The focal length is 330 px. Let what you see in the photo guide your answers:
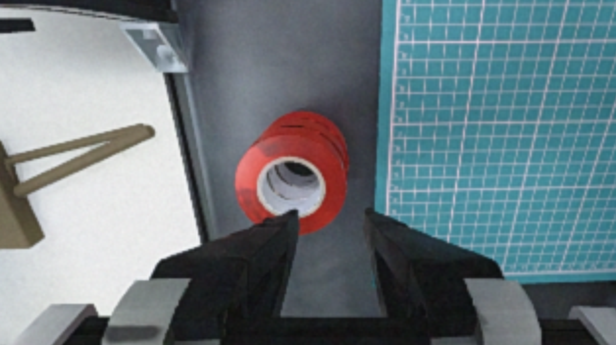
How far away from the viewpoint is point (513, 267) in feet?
0.84

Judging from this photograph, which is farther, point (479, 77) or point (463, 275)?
point (479, 77)

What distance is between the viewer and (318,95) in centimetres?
21.6

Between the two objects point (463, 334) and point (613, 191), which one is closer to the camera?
point (463, 334)

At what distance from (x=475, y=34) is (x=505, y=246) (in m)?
0.16

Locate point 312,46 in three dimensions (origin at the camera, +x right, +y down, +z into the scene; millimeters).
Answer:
(5, -77, 205)

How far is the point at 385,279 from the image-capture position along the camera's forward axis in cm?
12.9

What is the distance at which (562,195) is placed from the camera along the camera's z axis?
22.8 cm

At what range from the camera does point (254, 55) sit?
0.21 metres

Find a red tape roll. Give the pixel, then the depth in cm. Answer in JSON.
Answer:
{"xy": [279, 142], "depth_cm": 17.1}

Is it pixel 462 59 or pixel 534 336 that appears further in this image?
pixel 462 59

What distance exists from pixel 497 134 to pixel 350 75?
108mm

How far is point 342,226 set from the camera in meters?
0.25

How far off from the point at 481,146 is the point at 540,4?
8.9 cm

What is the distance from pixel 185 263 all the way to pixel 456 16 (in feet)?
0.64

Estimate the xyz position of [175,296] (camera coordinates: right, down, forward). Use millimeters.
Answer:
(-31, 30, 82)

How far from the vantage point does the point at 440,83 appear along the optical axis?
20.5 cm

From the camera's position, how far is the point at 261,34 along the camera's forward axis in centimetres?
20.5
